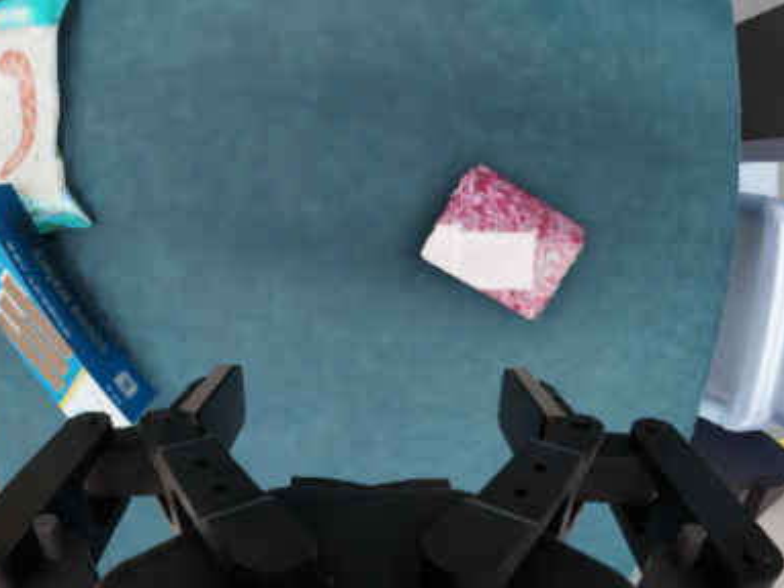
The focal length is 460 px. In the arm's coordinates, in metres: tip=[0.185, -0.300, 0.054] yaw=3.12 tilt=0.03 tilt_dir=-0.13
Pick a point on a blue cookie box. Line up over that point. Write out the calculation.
Blue cookie box: pixel (95, 375)
Going straight down, the gripper lands at: (380, 291)
Offset right in the image ≈ -0.195 m
Offset up in the image ≈ -0.055 m
Image right, in the arm's axes = (cos(yaw), sin(yaw)) = (cos(3.12), sin(3.12)) = (-1.000, 0.022)
Image up, in the arm's axes = (-sin(yaw), cos(yaw)) = (-0.022, -1.000)
Move = offset right * image right + offset up * image up = -0.195 * (-1.000, 0.022) + (-0.055) * (-0.022, -1.000) = (0.196, 0.051) m
Goal = tip + move = (0.185, -0.300) + (0.196, 0.051) = (0.381, -0.249) m
Length of the move = sqrt(0.196^2 + 0.051^2) = 0.203 m
Lined up before moving (within 0.02 m)? 0.203 >= 0.02, so no
